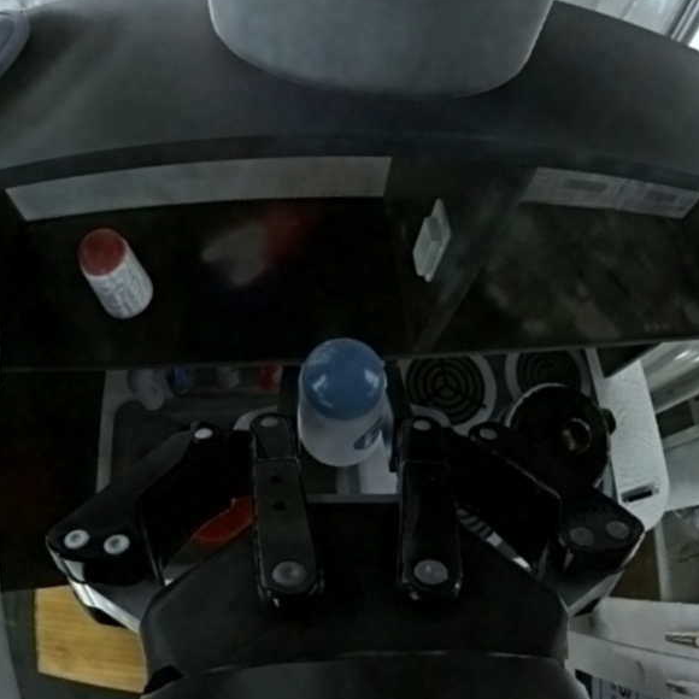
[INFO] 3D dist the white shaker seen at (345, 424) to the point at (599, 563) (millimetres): 89
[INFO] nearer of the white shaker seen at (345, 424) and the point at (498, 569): point at (498, 569)
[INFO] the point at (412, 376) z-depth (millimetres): 487
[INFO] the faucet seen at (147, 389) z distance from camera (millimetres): 316
